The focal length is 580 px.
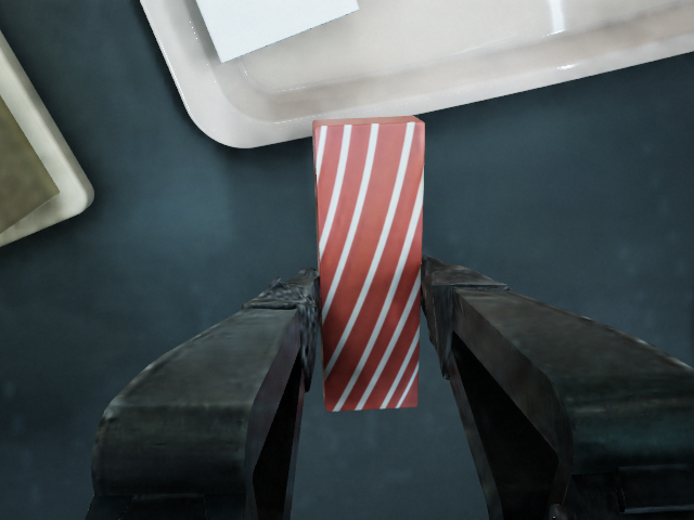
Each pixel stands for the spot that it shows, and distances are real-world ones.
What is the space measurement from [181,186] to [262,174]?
0.091ft

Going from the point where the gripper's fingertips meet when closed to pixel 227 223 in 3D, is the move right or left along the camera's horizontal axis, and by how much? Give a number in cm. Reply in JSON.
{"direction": "left", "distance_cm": 4.7}

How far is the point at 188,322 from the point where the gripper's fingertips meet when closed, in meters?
0.094

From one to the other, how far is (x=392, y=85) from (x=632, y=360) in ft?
0.404

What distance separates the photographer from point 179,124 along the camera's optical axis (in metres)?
0.187

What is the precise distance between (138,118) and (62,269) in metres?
0.062

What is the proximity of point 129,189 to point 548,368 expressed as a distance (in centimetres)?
15.7

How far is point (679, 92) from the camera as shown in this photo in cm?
19.5

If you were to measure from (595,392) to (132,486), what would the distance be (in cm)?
5.9

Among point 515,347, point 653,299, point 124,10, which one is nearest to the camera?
point 515,347

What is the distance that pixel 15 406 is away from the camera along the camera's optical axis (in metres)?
0.222

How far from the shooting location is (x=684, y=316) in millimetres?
228

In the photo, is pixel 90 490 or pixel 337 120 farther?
pixel 90 490

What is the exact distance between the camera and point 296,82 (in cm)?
18.2

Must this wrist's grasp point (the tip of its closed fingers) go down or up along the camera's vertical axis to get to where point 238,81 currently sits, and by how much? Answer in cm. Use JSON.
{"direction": "up", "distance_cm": 5.7}

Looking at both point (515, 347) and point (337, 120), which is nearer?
point (515, 347)

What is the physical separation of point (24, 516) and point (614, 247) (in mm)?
262

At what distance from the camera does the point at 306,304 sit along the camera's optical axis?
12.2cm

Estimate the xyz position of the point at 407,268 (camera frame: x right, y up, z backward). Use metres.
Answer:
(0.015, -0.002, -0.140)

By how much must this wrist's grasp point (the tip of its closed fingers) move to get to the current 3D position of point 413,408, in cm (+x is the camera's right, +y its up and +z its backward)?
(2.2, -5.8, -8.6)

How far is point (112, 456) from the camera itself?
7.1 cm

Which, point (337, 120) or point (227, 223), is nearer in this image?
point (337, 120)

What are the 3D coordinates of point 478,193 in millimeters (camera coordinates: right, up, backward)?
(46, 23, -203)

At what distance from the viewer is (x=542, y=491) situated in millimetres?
103

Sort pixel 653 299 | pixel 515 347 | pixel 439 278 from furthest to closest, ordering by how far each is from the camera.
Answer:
pixel 653 299 > pixel 439 278 > pixel 515 347

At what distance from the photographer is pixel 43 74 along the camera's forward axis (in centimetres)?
17.8

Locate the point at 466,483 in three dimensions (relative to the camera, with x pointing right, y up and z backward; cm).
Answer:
(5.2, -9.7, -25.2)
